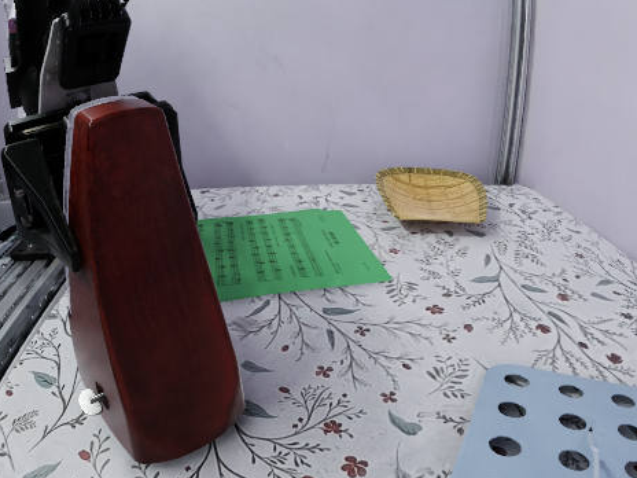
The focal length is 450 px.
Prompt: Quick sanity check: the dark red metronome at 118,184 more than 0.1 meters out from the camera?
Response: yep

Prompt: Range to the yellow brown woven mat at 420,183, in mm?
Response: 722 millimeters or so.

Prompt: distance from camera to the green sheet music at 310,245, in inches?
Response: The depth is 21.0 inches.

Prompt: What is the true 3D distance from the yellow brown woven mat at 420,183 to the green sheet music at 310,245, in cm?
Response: Looks like 27.6 centimeters.

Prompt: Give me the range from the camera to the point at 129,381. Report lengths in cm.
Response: Its depth is about 21.5 centimeters.

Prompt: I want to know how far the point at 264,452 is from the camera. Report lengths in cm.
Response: 25.9 centimeters.

